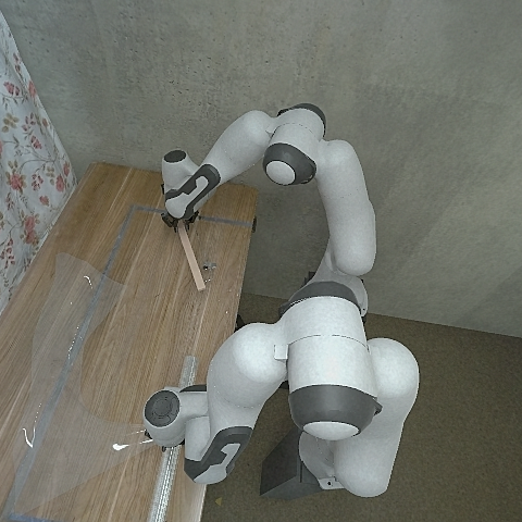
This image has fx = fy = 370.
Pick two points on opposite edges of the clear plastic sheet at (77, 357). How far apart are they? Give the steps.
Physical span ≈ 73.4 cm
Endpoints: (76, 230), (80, 486)
Span in the image = √((80 - 76)² + (486 - 230)²) = 256 px
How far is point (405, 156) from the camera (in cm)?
139.9
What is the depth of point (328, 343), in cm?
47.1
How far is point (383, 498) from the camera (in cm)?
173.4
